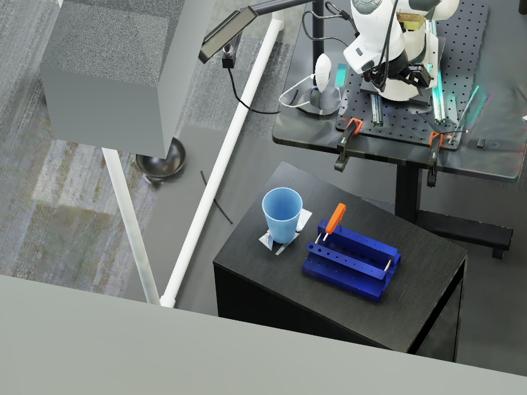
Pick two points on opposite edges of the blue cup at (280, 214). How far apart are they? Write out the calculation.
Real size ≈ 8.4 cm
Edge pixels: (262, 209), (298, 219)
Apparent size = √((298 − 262)² + (219 − 209)²) = 37 px
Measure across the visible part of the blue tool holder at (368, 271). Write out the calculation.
Real size ≈ 21.1 cm
Edge pixels: (307, 243), (391, 277)
Apparent size = √((391 − 307)² + (277 − 243)²) = 91 px
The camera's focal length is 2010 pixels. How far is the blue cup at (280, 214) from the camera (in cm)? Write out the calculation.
Depth = focal length × real size / apparent size = 2010 × 8.4 / 37 = 456.3 cm
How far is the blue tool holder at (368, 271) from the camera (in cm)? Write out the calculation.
Depth = focal length × real size / apparent size = 2010 × 21.1 / 91 = 466.1 cm
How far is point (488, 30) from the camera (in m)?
5.07
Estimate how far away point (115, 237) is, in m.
5.76
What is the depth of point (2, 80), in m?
6.07
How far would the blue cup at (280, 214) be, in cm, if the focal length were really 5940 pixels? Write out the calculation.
Depth = focal length × real size / apparent size = 5940 × 8.4 / 37 = 1348.5 cm
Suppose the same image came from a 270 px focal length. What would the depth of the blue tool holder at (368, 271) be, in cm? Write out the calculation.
Depth = focal length × real size / apparent size = 270 × 21.1 / 91 = 62.6 cm
